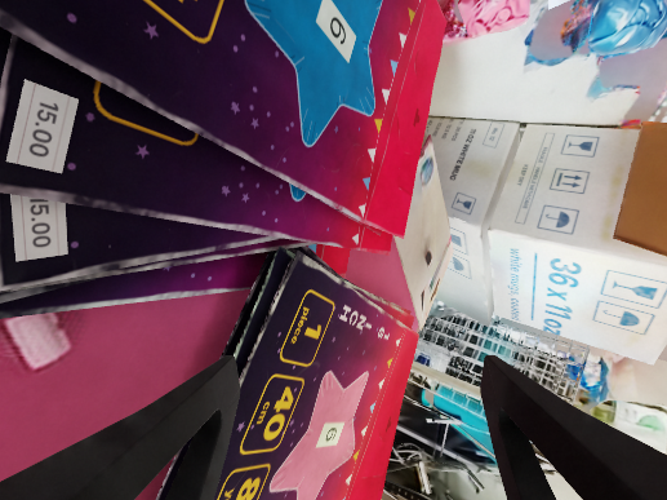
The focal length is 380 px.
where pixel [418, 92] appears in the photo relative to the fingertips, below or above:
above
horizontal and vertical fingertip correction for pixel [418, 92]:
right: 4 cm and up: 7 cm
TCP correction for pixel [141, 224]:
left: 8 cm and up: 3 cm
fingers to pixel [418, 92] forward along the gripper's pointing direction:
20 cm
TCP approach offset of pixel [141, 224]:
3 cm
